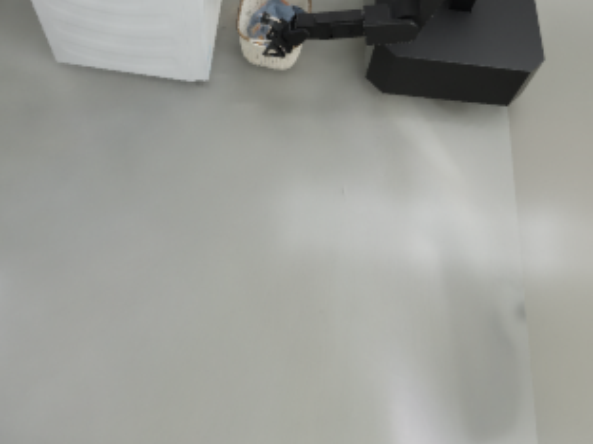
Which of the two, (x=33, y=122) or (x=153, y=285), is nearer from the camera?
(x=153, y=285)

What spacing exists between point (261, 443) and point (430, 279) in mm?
717

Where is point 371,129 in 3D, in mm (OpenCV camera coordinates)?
(280, -328, 2141)

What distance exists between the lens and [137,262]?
1.884m

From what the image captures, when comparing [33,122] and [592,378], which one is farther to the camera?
[33,122]

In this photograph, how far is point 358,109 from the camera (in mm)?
2173

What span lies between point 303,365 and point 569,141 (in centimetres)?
132.3

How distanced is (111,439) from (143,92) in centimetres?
110.5

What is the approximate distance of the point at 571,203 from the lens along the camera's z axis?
2081mm

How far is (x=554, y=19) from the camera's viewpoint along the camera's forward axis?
2.442 m

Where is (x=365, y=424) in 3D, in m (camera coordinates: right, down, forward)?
(0.210, 0.587, 1.729)

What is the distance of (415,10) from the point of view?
5.997ft

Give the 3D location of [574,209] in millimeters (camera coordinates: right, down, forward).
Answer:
(1020, -46, 2073)

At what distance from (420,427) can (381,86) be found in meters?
1.167

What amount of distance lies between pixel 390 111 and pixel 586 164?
0.775m

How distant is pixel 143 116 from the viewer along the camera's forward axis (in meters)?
2.090

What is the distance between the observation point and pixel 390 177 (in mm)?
2068

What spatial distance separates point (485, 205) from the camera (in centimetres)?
205.1

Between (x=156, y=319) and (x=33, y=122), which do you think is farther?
(x=33, y=122)

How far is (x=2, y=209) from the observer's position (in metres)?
1.924

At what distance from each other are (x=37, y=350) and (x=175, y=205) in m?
0.554
